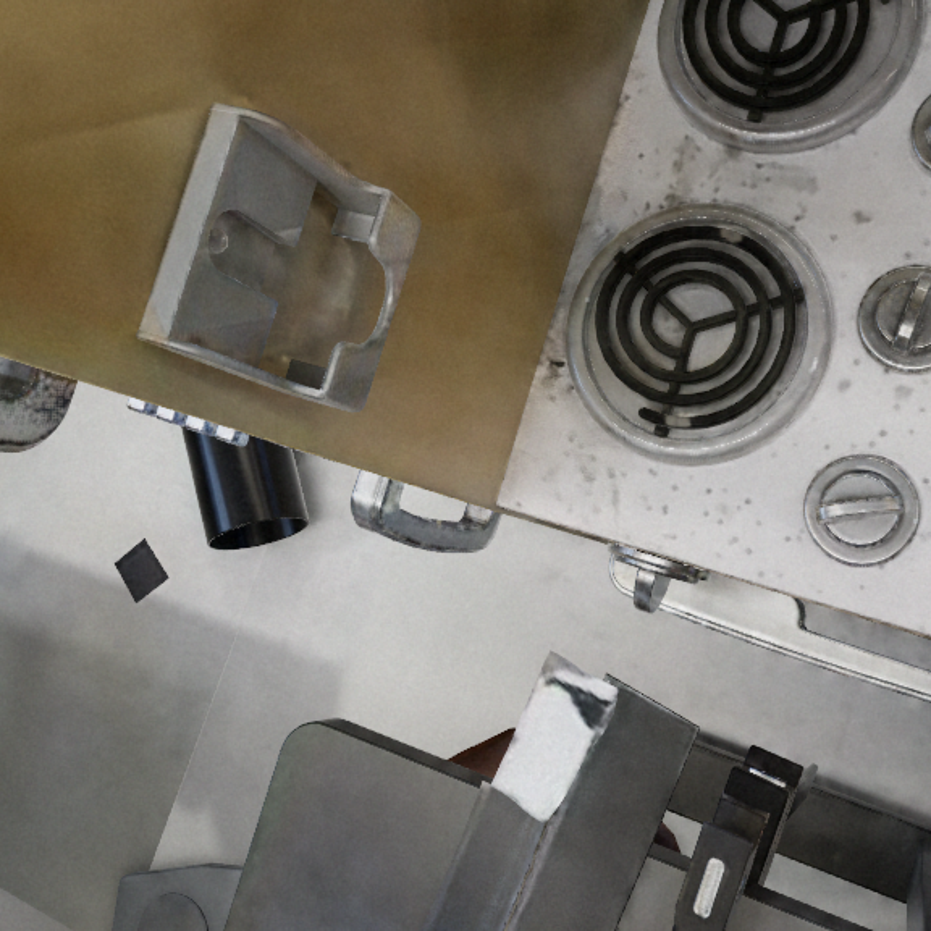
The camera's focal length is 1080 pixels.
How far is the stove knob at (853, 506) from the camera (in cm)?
48.6
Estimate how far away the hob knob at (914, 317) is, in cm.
52.5
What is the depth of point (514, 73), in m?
0.46
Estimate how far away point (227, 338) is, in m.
0.32
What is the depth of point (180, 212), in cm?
29.7
